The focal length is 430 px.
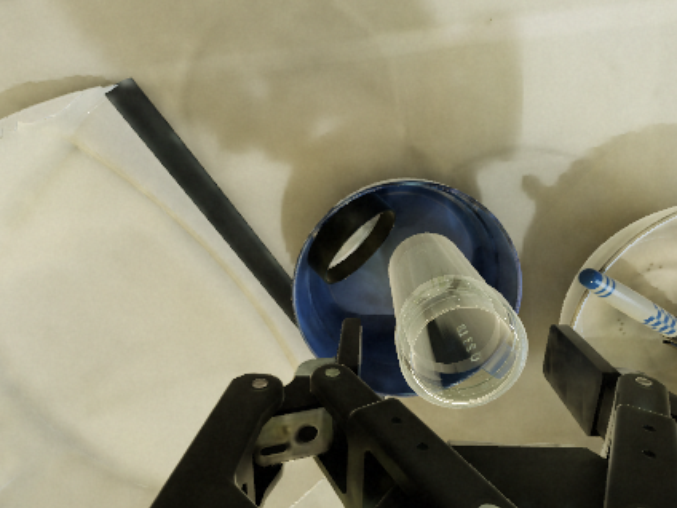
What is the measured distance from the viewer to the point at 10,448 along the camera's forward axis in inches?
10.46

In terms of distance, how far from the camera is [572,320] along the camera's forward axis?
19.4 cm

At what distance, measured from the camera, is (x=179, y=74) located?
229 mm

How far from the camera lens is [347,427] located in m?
0.097

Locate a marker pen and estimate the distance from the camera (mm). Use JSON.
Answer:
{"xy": [642, 309], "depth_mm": 193}

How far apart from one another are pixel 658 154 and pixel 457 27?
12.7cm

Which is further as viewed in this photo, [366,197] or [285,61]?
[285,61]

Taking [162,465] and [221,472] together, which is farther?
[162,465]

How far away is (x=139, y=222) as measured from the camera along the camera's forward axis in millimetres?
249

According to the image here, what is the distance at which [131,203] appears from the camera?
24.6 cm

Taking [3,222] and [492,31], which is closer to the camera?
[492,31]

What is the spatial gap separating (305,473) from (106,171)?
206 mm

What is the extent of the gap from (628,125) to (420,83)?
112 mm

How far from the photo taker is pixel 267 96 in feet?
0.754

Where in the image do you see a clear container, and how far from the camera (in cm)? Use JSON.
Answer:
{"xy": [452, 336], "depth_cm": 19.7}

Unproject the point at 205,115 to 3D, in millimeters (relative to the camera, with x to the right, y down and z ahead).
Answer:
(-68, -71, 234)

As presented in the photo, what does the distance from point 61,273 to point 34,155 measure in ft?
0.219

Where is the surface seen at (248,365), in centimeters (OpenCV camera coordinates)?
(-5.4, 6.8, 26.8)

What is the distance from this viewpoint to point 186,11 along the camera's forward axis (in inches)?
8.67
